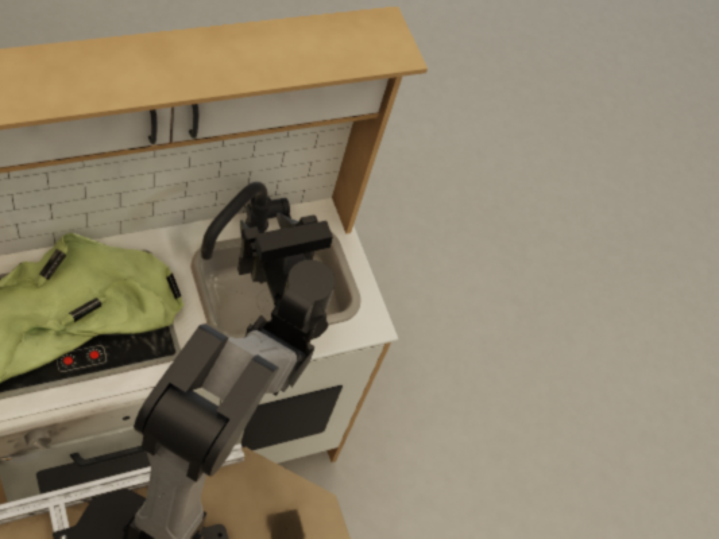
Question: Camera distance of the spot at pixel (464, 377)? Roughly is fine.
Answer: Approximately 219 centimeters.

Question: nearer the camera? the green cloth @ (136, 297) or the spot at pixel (15, 135)
Answer: The spot at pixel (15, 135).

Question: How far away from the viewer does the spot at pixel (564, 276) sit? Roughly is fine.
Answer: Approximately 238 centimeters.

Question: How far off is the spot at pixel (528, 423) from whoever took this picture? Roughly is fine.
Answer: Approximately 216 centimeters.

